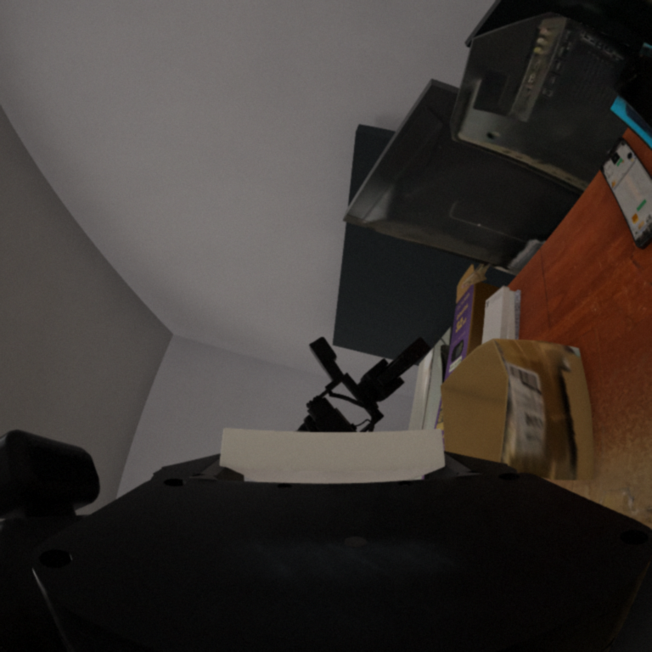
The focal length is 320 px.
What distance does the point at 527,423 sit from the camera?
0.839 feet

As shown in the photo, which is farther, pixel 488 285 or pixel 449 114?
pixel 488 285

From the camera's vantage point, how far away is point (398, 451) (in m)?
0.108

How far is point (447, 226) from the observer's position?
0.550m

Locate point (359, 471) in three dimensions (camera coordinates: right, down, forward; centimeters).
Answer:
(1.2, 5.2, 10.4)

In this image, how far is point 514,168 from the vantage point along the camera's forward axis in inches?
15.43

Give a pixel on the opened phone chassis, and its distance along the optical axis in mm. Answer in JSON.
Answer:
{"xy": [626, 179], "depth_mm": 237}

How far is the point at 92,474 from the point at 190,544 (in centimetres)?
38.3

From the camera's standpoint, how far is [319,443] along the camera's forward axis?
0.110 m

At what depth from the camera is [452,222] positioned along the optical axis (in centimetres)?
53.7

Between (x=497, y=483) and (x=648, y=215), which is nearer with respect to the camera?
(x=497, y=483)

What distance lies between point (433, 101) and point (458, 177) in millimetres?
141

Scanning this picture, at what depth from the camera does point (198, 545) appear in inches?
1.24

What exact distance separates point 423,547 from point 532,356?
1.177 feet

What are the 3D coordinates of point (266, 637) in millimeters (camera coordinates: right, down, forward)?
(-5, 26, 17)

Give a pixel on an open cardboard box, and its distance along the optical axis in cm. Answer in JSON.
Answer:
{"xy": [536, 409], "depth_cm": 26.6}

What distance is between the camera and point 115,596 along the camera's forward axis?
18mm

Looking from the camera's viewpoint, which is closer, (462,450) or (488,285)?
(462,450)
